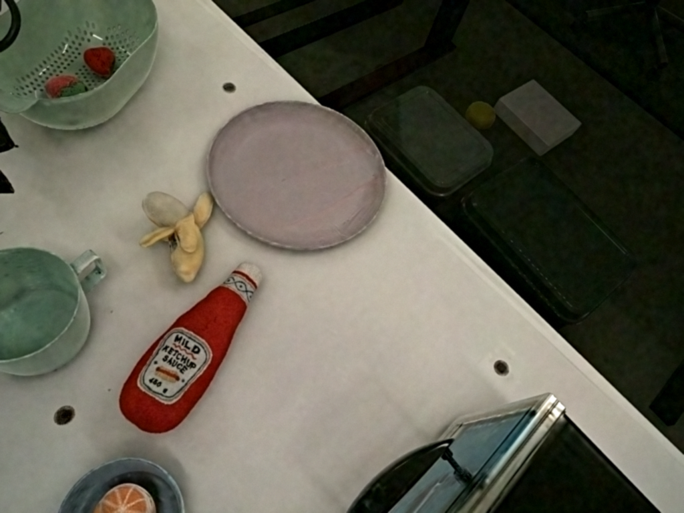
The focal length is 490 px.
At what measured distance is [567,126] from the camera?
5.584 feet

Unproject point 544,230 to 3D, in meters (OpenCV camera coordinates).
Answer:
(0.558, -0.071, 1.350)

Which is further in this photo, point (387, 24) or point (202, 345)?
point (387, 24)

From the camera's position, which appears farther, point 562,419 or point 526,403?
point 526,403

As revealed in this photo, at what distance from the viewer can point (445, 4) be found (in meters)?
1.616

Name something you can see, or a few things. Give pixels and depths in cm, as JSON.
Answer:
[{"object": "red ketchup bottle", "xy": [162, 409], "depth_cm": 50.1}, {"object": "pink plate", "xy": [286, 160], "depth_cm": 75.2}, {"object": "green cup", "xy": [43, 307], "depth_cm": 58.5}, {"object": "red strawberry", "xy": [105, 55], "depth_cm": 73.1}]

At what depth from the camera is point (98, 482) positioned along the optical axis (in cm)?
50.0

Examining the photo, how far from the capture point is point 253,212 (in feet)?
2.296

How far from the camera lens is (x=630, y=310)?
1.475 metres

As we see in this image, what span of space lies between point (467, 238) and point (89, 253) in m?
1.089

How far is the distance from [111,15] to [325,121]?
36.8cm

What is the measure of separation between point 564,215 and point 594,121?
2.194ft

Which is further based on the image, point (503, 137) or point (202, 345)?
point (503, 137)

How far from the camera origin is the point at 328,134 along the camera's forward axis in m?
0.792

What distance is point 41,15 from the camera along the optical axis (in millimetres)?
709

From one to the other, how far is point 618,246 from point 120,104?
4.254ft

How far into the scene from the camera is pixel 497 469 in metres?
0.400

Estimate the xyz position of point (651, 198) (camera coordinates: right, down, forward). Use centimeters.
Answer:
(108.0, -20.4, 171.1)
